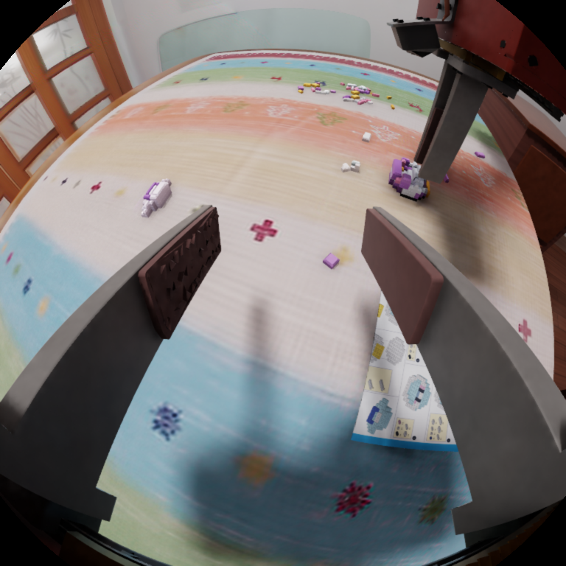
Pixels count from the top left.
Query: How much distance separates the camera from pixel (189,407) in centimetres?
Result: approximately 12.4 centimeters
Query: Please compute the straight-line distance between pixel (505,299) and pixel (393,90). Report lengths in centimetres.
Result: approximately 40.9 centimeters
Query: How far back from the lens is pixel (452,452) in centimetres?
Result: approximately 10.2 centimeters
Query: Pixel (286,161) is it farther from camera than pixel (505,299)? Yes or no?
Result: yes
